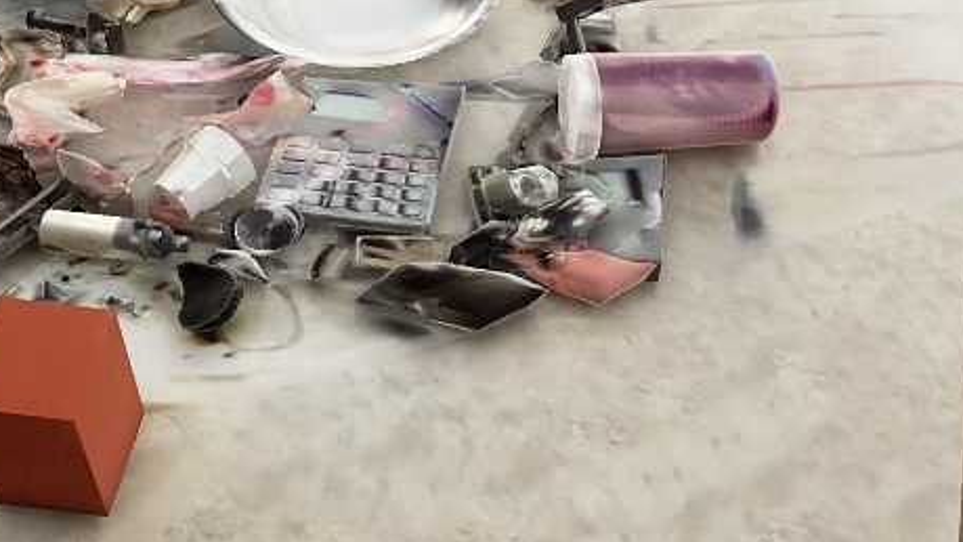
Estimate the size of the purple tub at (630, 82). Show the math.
True size ≈ 17.5 cm
Edge pixels: (558, 106), (780, 103)
Size in the image = √((780 − 558)² + (106 − 103)²) = 222 px
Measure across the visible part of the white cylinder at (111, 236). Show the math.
True size ≈ 11.5 cm
Edge pixels: (25, 227), (190, 246)
Size in the image = √((190 − 25)² + (246 − 227)²) = 166 px
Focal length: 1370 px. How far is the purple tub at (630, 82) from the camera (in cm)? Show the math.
Depth = focal length × true size ÷ size in the image = 1370 × 17.5 ÷ 222 = 108.0 cm
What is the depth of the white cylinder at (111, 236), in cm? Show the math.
Depth = focal length × true size ÷ size in the image = 1370 × 11.5 ÷ 166 = 94.9 cm
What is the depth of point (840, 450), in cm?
93.0
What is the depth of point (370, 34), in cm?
114.1
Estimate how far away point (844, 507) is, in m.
0.90
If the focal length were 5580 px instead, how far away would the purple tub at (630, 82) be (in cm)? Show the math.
Depth = focal length × true size ÷ size in the image = 5580 × 17.5 ÷ 222 = 439.9 cm
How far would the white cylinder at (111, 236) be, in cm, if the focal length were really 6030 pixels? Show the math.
Depth = focal length × true size ÷ size in the image = 6030 × 11.5 ÷ 166 = 417.7 cm
